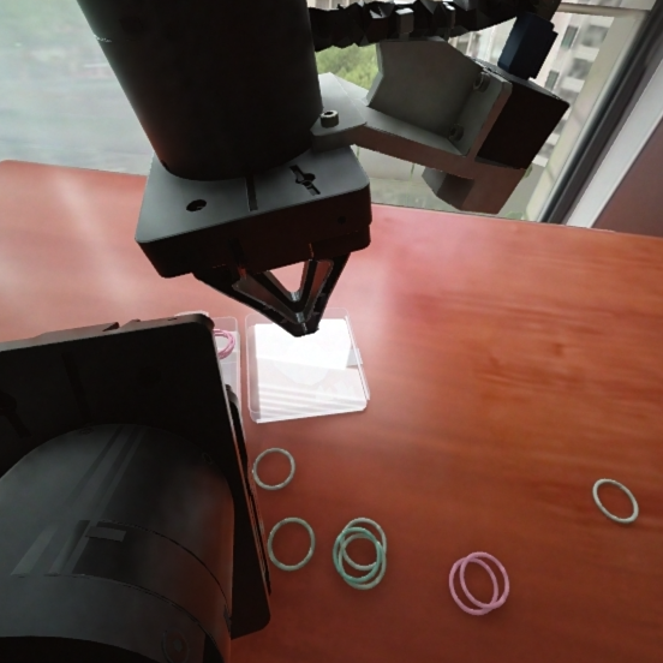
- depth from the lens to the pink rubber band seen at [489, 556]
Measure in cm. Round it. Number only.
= 16
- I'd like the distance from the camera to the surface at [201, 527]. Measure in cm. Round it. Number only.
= 7
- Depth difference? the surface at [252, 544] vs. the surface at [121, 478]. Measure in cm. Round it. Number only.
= 4
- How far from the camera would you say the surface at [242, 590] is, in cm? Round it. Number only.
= 11
